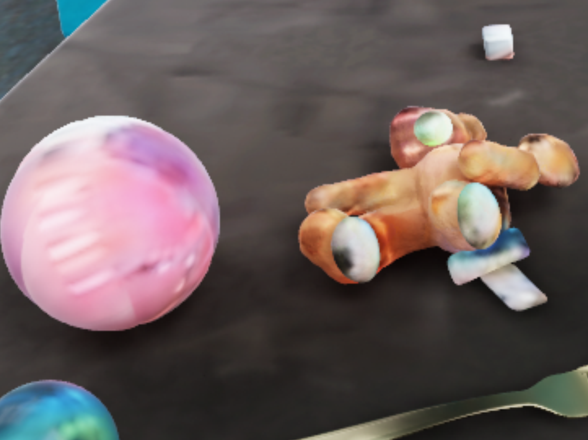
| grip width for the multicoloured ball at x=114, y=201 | 0.105 meters |
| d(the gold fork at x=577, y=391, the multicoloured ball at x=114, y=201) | 0.225 meters |
